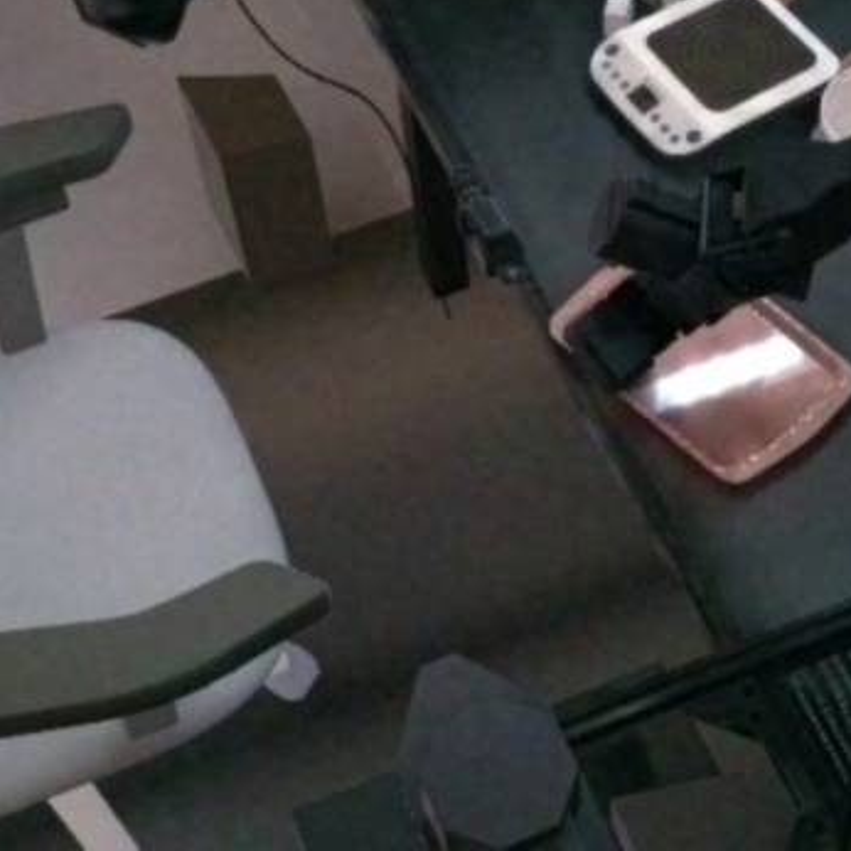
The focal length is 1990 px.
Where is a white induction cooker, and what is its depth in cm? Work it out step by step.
Location: (662, 65)
Opposite edges: (620, 114), (798, 22)
Span in the image = sqrt((798 - 620)^2 + (114 - 22)^2) = 200 px
Real span ≈ 18.4 cm
Depth = focal length * real span / span in the image = 1990 * 18.4 / 200 = 183.1 cm
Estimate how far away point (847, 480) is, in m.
1.503
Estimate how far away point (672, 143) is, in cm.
169.6
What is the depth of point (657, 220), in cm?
134.1
